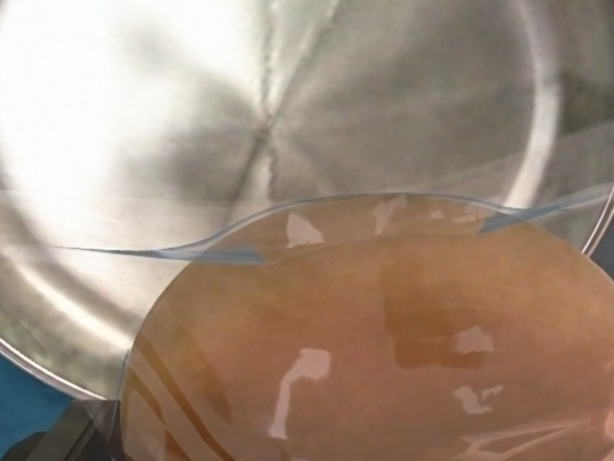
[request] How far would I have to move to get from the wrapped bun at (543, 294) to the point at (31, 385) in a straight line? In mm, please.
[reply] 141mm.
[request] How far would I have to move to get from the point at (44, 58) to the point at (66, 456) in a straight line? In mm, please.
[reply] 78mm.
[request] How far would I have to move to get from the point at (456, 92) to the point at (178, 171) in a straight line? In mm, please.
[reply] 56mm.
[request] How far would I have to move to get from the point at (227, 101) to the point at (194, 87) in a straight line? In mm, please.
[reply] 7mm.
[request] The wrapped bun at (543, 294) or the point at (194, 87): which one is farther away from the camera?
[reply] The point at (194, 87).
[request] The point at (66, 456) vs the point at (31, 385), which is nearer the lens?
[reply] The point at (66, 456).
